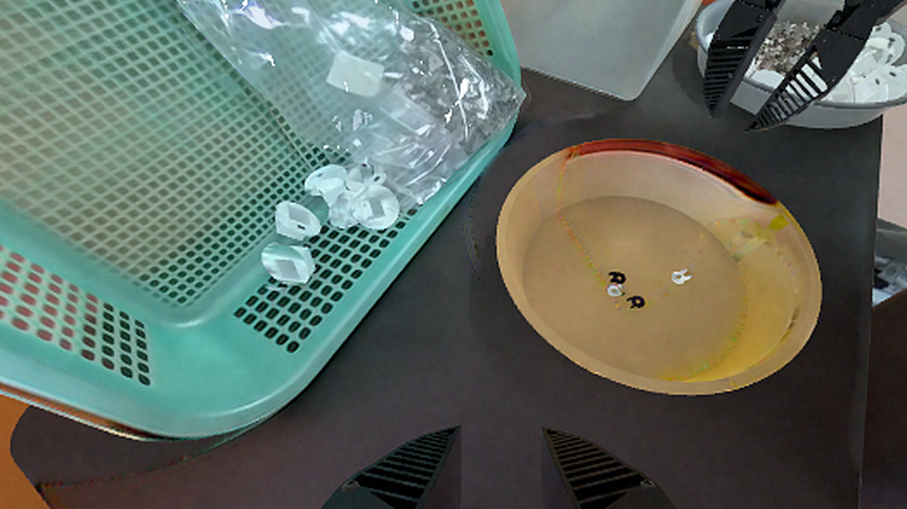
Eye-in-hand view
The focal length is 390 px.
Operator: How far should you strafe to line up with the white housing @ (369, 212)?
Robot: 112 mm to the left.
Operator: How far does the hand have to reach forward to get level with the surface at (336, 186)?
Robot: 179 mm.
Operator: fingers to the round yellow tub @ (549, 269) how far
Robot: 182 mm.
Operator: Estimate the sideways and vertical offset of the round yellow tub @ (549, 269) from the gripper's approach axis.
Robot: 36 mm to the right, then 73 mm up.
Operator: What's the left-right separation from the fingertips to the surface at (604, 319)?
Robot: 73 mm to the right.
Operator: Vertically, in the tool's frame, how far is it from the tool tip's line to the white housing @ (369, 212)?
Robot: 121 mm up.
